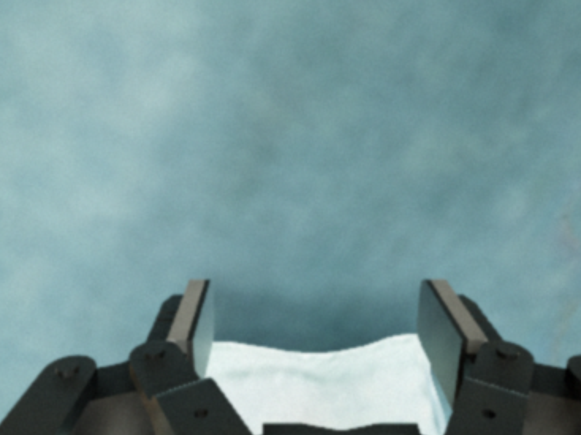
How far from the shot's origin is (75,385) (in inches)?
4.38

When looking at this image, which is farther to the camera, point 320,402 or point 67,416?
point 320,402

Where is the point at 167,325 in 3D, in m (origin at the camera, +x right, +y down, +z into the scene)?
(-0.034, 0.030, 0.144)

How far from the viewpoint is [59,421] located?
101mm

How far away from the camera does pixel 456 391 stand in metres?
0.137

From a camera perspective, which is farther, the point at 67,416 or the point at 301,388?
the point at 301,388

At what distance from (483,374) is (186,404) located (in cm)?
6.6

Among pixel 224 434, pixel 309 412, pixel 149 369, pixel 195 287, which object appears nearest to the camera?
pixel 224 434

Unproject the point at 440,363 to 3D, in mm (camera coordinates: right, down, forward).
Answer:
(43, 41, 148)

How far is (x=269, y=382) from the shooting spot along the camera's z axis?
20.6cm

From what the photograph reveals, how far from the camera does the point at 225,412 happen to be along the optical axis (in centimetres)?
9.7

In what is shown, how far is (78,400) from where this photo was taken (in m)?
0.108

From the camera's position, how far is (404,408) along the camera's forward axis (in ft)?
0.649

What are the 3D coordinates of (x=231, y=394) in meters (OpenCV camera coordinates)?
(-0.023, 0.069, 0.202)

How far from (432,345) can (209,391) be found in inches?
3.10

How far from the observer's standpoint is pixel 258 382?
8.09 inches

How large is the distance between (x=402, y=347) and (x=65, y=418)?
0.138 metres

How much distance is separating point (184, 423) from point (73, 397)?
0.029 metres

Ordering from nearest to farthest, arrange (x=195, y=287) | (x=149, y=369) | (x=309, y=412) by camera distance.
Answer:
(x=149, y=369)
(x=195, y=287)
(x=309, y=412)

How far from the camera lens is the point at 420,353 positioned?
207 millimetres

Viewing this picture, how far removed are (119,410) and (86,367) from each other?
0.48 inches

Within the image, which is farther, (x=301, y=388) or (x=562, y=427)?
(x=301, y=388)

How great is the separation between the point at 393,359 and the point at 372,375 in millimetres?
11
